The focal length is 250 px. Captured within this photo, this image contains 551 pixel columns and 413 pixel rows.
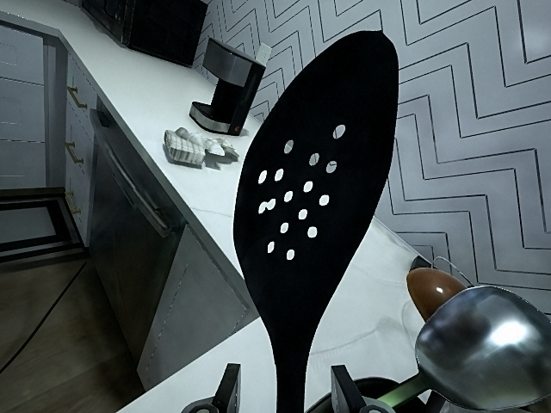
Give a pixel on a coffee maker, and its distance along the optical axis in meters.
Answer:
[235,65], 0.742 meters

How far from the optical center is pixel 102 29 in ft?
4.198

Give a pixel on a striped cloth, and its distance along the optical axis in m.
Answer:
(212,144), 0.660 m

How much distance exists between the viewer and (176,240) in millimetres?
614

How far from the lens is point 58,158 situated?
1.318 meters

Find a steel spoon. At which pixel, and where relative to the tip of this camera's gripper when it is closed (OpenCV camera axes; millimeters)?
[509,366], offset (165, 22, 44)

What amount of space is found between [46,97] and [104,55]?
0.394m

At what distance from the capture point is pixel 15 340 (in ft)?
3.077

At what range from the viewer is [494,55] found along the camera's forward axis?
643mm

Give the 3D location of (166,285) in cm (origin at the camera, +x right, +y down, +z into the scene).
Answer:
(-28.0, 20.3, 65.3)

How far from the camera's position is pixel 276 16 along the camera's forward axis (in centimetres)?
107.7

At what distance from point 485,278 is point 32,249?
1813 mm

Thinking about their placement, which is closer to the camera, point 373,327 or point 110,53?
point 373,327

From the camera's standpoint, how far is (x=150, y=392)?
10.09 inches

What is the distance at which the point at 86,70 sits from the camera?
82.4 centimetres

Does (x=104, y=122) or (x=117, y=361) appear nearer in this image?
(x=104, y=122)

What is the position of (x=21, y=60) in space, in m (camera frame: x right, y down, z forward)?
(-0.990, -0.570, 1.001)

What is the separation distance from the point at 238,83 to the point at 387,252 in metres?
0.686

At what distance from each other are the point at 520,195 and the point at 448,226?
0.183 meters

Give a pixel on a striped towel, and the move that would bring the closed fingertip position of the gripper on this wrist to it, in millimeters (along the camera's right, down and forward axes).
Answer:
(173,142), offset (-247, -246, 462)

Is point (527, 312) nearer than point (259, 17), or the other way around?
point (527, 312)

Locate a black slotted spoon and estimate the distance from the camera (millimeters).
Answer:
[317,265], 129 millimeters
